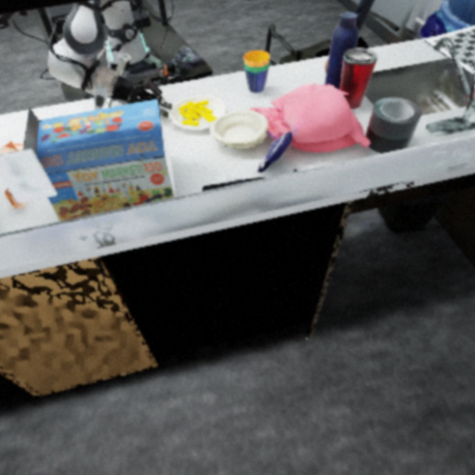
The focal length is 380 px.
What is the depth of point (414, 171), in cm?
90.6
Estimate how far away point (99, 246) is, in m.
0.857
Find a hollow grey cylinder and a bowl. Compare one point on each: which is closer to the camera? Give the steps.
Hollow grey cylinder: pixel (398, 130), depth ≈ 93.3 cm
Bowl: pixel (245, 126), depth ≈ 109.8 cm
Comparison: 93.3 < 109.8
Closer: hollow grey cylinder
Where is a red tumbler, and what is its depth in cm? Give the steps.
Position in the image: (358, 74)
Edges: (341, 82), (367, 85)
Size in pixels = √((367 - 341)² + (85 - 82)²) = 26 px
Actual size ≈ 7.4 cm
Distance from the camera = focal length · actual size / size in pixels = 380 · 7.4 / 26 = 108.2 cm
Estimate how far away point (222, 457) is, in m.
1.322
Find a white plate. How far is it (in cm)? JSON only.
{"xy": [217, 112], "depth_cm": 116.5}
